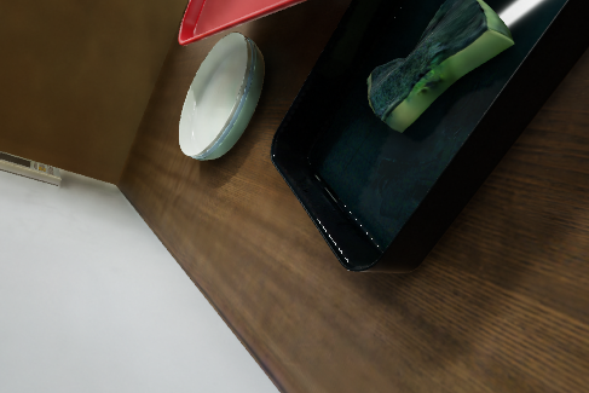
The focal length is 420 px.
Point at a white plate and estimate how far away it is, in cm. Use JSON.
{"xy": [225, 85], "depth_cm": 60.4}
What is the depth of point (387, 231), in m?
0.290
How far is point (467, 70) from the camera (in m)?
0.276
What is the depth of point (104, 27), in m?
0.983
